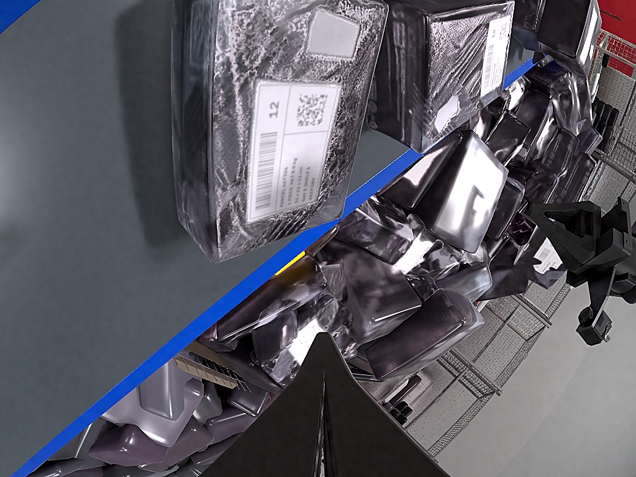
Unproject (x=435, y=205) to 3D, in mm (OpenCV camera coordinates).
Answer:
(311, -88, 779)

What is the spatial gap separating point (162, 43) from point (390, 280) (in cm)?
70.0

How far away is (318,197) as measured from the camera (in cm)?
37.8

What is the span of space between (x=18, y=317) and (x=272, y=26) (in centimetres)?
47.3

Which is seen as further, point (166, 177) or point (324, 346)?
point (166, 177)

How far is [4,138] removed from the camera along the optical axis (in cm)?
17.9

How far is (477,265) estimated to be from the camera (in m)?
0.914

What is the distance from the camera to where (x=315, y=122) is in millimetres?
304

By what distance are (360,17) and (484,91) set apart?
34.5cm

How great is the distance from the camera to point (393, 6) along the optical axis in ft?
0.963

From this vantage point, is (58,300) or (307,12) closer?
(307,12)

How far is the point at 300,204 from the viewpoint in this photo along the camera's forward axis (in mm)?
364

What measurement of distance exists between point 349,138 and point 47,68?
341mm

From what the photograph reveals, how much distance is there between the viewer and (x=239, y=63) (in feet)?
0.693

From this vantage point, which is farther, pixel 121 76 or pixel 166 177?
pixel 166 177

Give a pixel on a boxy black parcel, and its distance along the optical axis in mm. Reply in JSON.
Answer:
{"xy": [307, 101], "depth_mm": 280}

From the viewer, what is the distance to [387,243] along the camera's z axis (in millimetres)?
763

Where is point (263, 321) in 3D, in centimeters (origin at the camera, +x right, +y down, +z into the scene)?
(-11.4, 17.4, 62.5)
